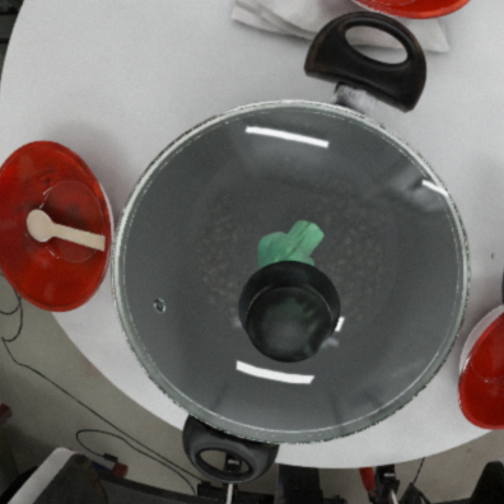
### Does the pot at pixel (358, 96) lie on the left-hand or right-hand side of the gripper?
Right.

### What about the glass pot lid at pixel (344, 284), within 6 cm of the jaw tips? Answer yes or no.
No.

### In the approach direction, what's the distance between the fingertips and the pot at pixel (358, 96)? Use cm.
17 cm.

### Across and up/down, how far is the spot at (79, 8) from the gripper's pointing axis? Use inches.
Left 10 in; up 10 in.

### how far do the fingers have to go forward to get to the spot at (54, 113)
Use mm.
265 mm.

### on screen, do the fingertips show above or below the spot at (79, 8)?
Below.

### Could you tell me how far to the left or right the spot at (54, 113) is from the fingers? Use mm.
Left 267 mm.

